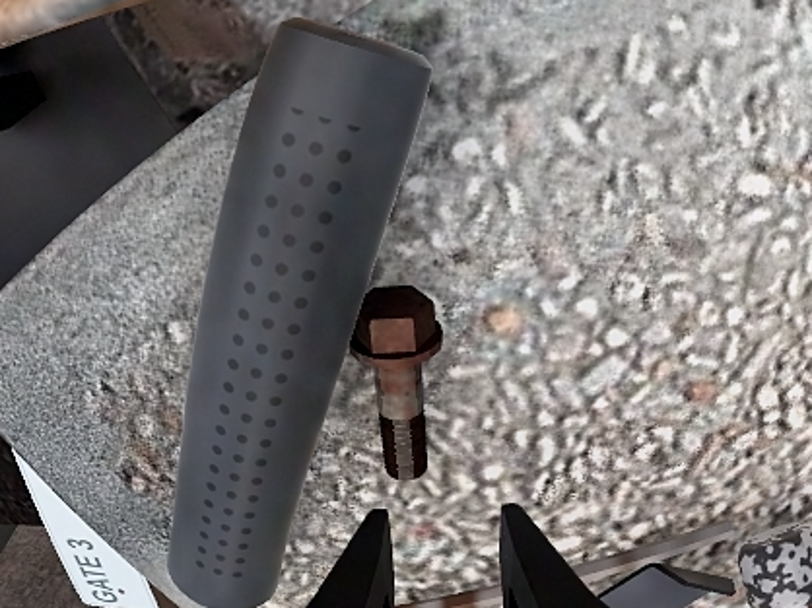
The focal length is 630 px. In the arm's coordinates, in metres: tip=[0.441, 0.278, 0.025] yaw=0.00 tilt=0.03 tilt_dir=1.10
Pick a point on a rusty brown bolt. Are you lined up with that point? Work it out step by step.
Rusty brown bolt: pixel (408, 313)
Going straight down, the gripper lands at: (437, 416)
Offset right in the image: about -0.005 m
Offset up in the image: about 0.032 m
Image right, in the arm's axes = (cos(yaw), sin(yaw)) = (cos(0.00), sin(0.00)) = (1.000, 0.000)
Image up, in the arm's axes = (-sin(yaw), cos(yaw)) = (0.000, 1.000)
Move = offset right * image right + offset up * image up = -0.005 * (1.000, 0.000) + 0.032 * (0.000, 1.000) = (-0.005, 0.032) m
Target = tip + move = (0.441, 0.278) + (-0.005, 0.032) = (0.436, 0.310) m
Distance to move = sqrt((-0.005)^2 + 0.032^2) = 0.032 m
Lined up (within 0.02 m)? 0.032 >= 0.02, so no
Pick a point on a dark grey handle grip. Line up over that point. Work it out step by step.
Dark grey handle grip: pixel (255, 370)
Going straight down, the gripper lands at: (437, 416)
Offset right in the image: about -0.032 m
Offset up in the image: about 0.029 m
Image right, in the arm's axes = (cos(yaw), sin(yaw)) = (cos(0.00), sin(0.00)) = (1.000, 0.000)
Image up, in the arm's axes = (-sin(yaw), cos(yaw)) = (0.000, 1.000)
Move = offset right * image right + offset up * image up = -0.032 * (1.000, 0.000) + 0.029 * (0.000, 1.000) = (-0.032, 0.029) m
Target = tip + move = (0.441, 0.278) + (-0.032, 0.029) = (0.409, 0.307) m
Distance to move = sqrt((-0.032)^2 + 0.029^2) = 0.043 m
Already lined up (within 0.02 m)? 0.043 >= 0.02, so no
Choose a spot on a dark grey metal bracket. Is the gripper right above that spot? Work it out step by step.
Dark grey metal bracket: pixel (643, 593)
Going straight down, the gripper lands at: (437, 416)
Offset right in the image: about 0.058 m
Offset up in the image: about -0.065 m
Image right, in the arm's axes = (cos(yaw), sin(yaw)) = (cos(0.00), sin(0.00)) = (1.000, 0.000)
Image up, in the arm's axes = (-sin(yaw), cos(yaw)) = (0.000, 1.000)
Move = offset right * image right + offset up * image up = 0.058 * (1.000, 0.000) + (-0.065) * (0.000, 1.000) = (0.058, -0.065) m
Target = tip + move = (0.441, 0.278) + (0.058, -0.065) = (0.499, 0.213) m
Distance to move = sqrt(0.058^2 + (-0.065)^2) = 0.087 m
Lined up (within 0.02 m)? 0.087 >= 0.02, so no
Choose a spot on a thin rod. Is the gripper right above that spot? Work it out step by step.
Thin rod: pixel (591, 570)
Going straight down, the gripper lands at: (437, 416)
Offset right in the image: about 0.040 m
Offset up in the image: about -0.052 m
Image right, in the arm's axes = (cos(yaw), sin(yaw)) = (cos(0.00), sin(0.00)) = (1.000, 0.000)
Image up, in the arm's axes = (-sin(yaw), cos(yaw)) = (0.000, 1.000)
Move = offset right * image right + offset up * image up = 0.040 * (1.000, 0.000) + (-0.052) * (0.000, 1.000) = (0.040, -0.052) m
Target = tip + move = (0.441, 0.278) + (0.040, -0.052) = (0.481, 0.226) m
Distance to move = sqrt(0.040^2 + (-0.052)^2) = 0.066 m
Lined up (within 0.02 m)? 0.066 >= 0.02, so no
